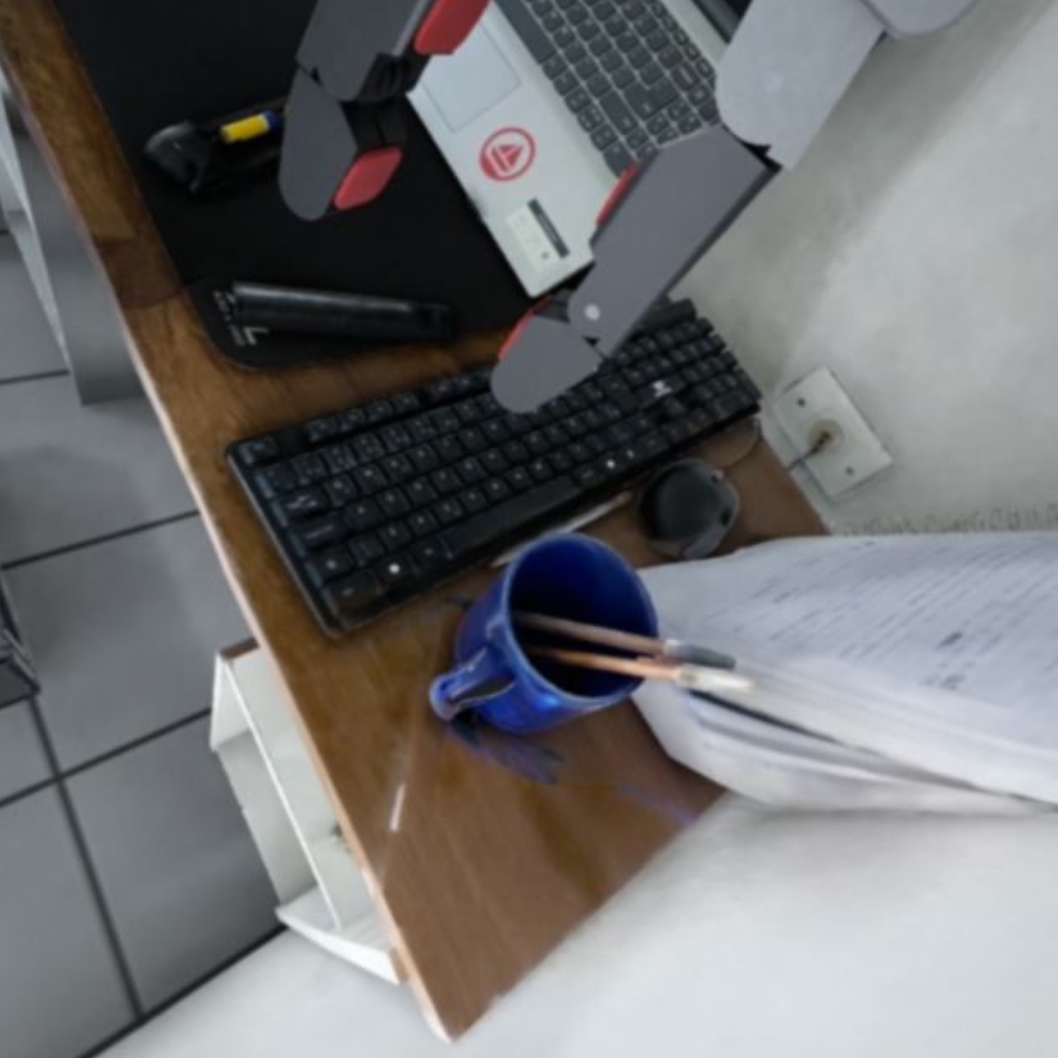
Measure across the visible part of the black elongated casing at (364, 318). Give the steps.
Actual size ≈ 14.1 cm
Opposite edges: (233, 303), (451, 328)
Size in pixels = √((451 - 233)² + (328 - 303)²) = 219 px
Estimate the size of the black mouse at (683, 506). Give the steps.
Actual size ≈ 6.8 cm
Opposite edges: (646, 484), (726, 532)
Size in pixels = √((726 - 646)² + (532 - 484)²) = 93 px
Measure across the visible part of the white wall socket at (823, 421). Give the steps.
Actual size ≈ 11.3 cm
Opposite edges: (798, 383), (863, 480)
Size in pixels = √((863 - 798)² + (480 - 383)²) = 117 px
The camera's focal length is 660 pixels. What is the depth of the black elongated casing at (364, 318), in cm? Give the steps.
Distance from the camera = focal length × actual size / size in pixels = 660 × 14.1 / 219 = 42.5 cm
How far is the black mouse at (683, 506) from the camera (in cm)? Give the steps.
Distance from the camera = focal length × actual size / size in pixels = 660 × 6.8 / 93 = 48.3 cm
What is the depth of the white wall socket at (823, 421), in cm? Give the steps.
Distance from the camera = focal length × actual size / size in pixels = 660 × 11.3 / 117 = 63.7 cm
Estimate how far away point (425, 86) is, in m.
0.584
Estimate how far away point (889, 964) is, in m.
0.196
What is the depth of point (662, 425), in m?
0.531
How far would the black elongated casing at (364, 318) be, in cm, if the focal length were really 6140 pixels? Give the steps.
Distance from the camera = focal length × actual size / size in pixels = 6140 × 14.1 / 219 = 395.3 cm
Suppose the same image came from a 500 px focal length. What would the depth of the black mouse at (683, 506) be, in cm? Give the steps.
Distance from the camera = focal length × actual size / size in pixels = 500 × 6.8 / 93 = 36.6 cm
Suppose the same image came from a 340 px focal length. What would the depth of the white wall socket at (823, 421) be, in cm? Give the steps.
Distance from the camera = focal length × actual size / size in pixels = 340 × 11.3 / 117 = 32.8 cm
